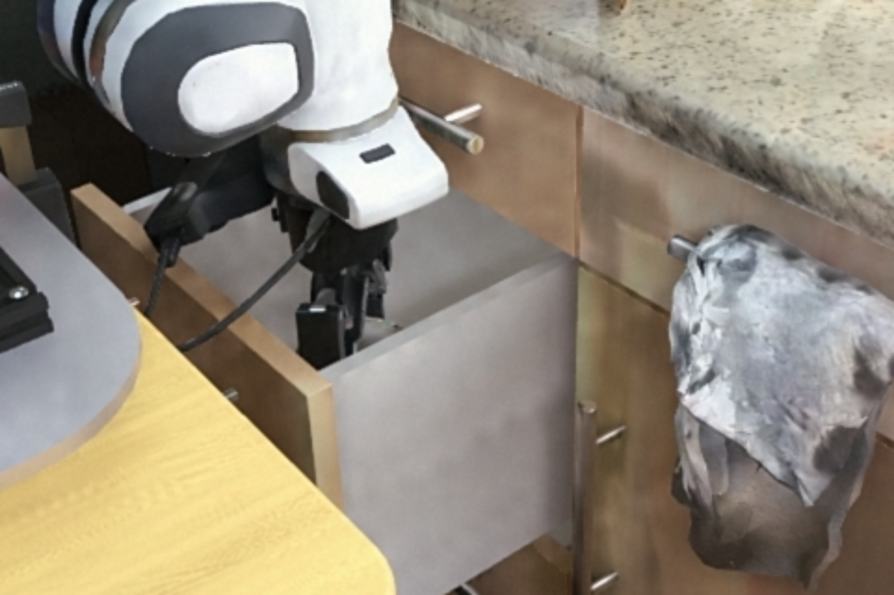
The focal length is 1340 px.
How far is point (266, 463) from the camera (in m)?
0.569
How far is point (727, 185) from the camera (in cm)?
70.7
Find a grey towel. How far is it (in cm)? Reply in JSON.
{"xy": [748, 307], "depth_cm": 64.7}
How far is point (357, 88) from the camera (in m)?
0.771
